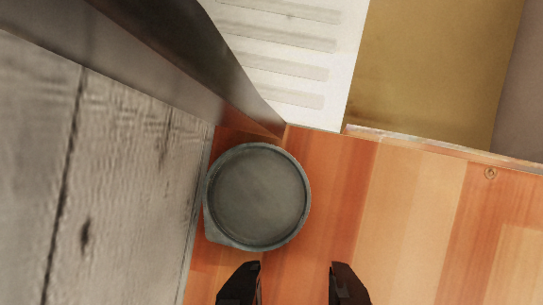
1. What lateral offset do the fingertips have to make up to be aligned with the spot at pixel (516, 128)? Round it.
18 cm to the right.
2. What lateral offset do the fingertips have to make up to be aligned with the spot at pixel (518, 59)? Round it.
20 cm to the right.
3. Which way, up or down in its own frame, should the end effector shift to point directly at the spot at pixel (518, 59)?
You'd move up.
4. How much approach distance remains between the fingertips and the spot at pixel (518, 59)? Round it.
14 cm forward.
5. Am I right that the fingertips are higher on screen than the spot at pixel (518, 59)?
No.
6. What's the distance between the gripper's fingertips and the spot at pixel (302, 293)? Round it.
approx 4 cm
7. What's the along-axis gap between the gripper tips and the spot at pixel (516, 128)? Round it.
10 cm or so.
